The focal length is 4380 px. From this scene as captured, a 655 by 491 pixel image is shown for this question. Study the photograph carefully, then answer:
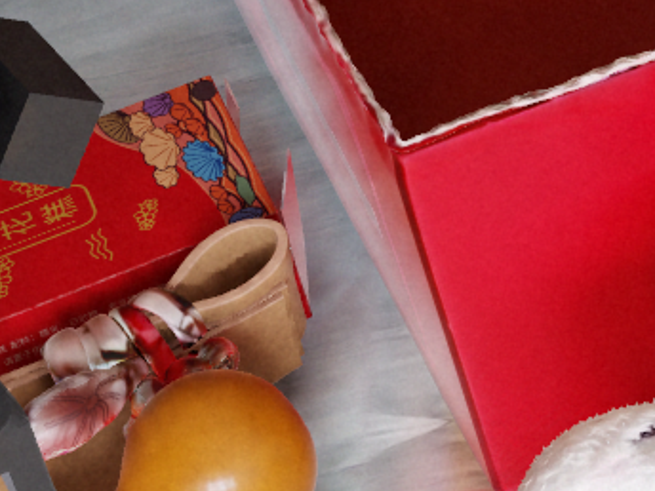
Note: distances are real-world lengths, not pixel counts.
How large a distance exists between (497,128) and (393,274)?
0.12 m

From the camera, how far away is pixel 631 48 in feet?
4.28

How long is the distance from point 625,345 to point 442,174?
8.3 centimetres

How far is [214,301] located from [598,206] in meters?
0.13

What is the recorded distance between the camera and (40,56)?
107.6 cm

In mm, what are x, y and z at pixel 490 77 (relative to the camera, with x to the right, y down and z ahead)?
(49, -50, 1312)

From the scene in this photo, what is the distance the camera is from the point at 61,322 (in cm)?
123.5

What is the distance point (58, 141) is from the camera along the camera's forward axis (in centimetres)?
106.3

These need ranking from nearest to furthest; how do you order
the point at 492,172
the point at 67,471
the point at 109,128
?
the point at 492,172
the point at 67,471
the point at 109,128

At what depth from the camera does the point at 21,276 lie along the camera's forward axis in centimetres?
124.1

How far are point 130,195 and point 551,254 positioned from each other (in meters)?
0.17

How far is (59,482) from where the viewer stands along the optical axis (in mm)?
1206

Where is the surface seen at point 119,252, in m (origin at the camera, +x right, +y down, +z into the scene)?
(-0.059, 0.002, 1.239)

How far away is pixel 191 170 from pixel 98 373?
9.0 cm

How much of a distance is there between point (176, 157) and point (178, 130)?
13 millimetres

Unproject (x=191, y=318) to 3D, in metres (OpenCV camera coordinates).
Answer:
(-0.037, 0.020, 1.206)

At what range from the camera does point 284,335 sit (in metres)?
1.22

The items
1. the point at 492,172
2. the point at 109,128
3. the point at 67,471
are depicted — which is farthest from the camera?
the point at 109,128

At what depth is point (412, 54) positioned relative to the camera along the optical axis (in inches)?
52.37

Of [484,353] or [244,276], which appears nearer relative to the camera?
[484,353]

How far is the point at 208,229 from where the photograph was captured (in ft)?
4.06

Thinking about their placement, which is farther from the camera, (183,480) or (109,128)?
(109,128)

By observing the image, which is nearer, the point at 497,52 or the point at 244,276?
the point at 244,276
